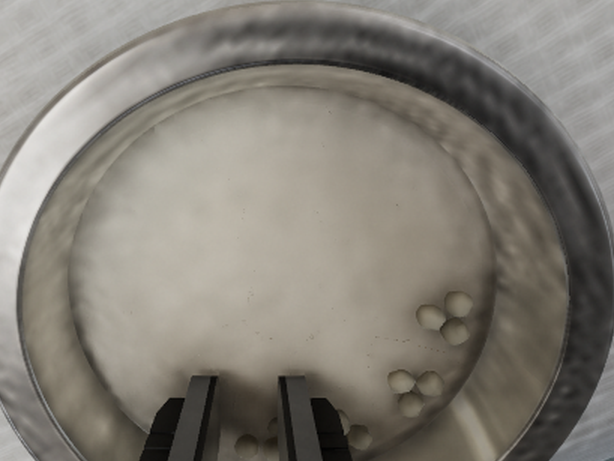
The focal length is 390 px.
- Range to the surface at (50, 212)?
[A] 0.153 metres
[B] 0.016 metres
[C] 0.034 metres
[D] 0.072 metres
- D
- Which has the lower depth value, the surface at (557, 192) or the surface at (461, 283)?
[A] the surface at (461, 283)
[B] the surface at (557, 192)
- B
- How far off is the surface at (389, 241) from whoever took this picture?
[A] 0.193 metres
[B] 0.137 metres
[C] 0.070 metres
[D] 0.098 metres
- D
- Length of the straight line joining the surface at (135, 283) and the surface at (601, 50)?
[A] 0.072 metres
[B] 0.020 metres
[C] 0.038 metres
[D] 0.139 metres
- D
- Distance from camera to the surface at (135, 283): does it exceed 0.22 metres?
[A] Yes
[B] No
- B
